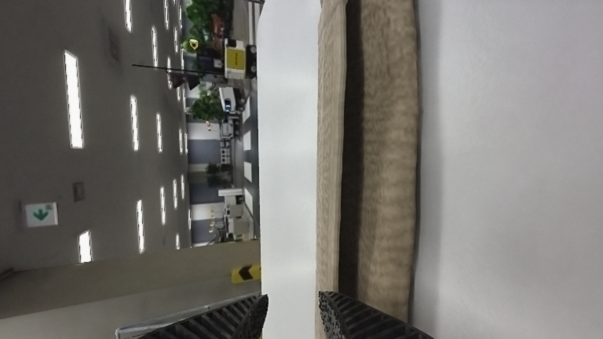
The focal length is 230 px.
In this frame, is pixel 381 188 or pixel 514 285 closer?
pixel 514 285

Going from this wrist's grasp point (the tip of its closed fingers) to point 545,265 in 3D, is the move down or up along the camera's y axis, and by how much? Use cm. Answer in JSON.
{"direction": "up", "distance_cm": 3.0}

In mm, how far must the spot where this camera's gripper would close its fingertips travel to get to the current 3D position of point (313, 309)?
154

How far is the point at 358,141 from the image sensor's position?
13.5 cm

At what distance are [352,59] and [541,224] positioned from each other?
109 millimetres

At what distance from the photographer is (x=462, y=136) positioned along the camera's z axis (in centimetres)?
8.8

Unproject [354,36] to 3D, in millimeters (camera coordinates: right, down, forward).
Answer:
(29, -72, 126)

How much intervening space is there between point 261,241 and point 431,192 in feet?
1.464

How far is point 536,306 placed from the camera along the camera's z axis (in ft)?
0.227

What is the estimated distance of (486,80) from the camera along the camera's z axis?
0.262ft

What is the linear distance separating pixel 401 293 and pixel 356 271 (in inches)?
1.61

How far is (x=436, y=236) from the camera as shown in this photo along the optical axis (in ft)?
0.329

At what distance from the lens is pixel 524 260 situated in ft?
0.235

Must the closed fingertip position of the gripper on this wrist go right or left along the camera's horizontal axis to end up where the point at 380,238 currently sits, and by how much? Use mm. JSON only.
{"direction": "right", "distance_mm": 41}

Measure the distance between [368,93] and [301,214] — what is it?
0.551 feet

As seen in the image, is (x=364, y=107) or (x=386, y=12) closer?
(x=386, y=12)

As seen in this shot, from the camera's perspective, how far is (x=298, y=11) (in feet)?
0.809

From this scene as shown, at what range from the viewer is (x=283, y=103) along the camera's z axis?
0.310 meters

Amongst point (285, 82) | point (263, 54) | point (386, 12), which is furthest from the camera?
point (263, 54)

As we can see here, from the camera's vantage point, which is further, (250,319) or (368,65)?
(368,65)

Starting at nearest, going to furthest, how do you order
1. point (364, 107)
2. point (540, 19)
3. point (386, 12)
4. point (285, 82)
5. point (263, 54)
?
point (540, 19)
point (386, 12)
point (364, 107)
point (285, 82)
point (263, 54)

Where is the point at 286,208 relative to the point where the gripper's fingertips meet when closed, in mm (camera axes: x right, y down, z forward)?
(-17, -5, 209)

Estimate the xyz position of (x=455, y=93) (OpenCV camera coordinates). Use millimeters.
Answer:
(60, -29, 90)

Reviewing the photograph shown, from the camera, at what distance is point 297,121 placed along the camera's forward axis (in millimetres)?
260

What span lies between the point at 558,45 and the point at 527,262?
0.206 ft

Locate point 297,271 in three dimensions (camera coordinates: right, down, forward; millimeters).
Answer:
(-4, 122, 277)
